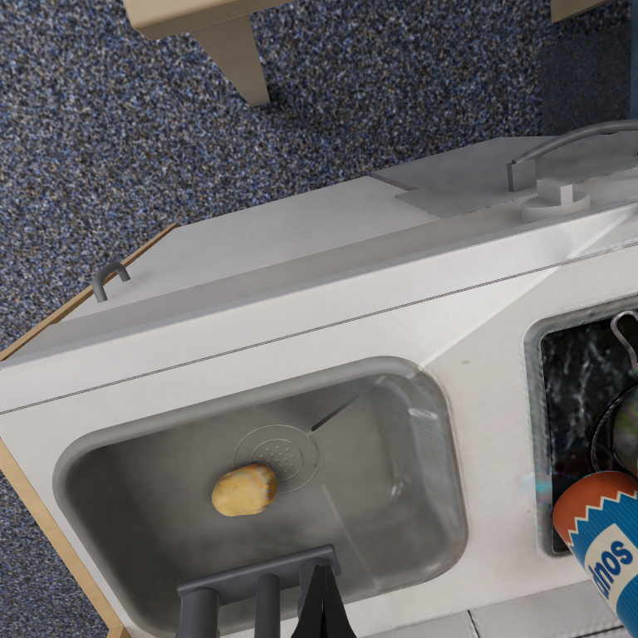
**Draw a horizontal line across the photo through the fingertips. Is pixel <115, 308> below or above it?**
Above.

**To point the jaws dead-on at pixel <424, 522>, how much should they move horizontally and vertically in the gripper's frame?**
8.1 cm to the right, 8.6 cm down.

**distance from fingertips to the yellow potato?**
17.6 cm.

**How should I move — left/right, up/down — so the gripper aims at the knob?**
13.2 cm to the right, 15.1 cm up.

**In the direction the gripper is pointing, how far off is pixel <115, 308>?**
17.3 cm.

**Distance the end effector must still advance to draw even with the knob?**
11.4 cm.

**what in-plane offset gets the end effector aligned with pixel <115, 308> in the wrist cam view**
14.8 cm to the left, 8.2 cm up.

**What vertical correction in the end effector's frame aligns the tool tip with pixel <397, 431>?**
1.3 cm down.

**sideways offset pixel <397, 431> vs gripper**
5.9 cm to the right.

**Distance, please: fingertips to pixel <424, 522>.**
21.7 cm.

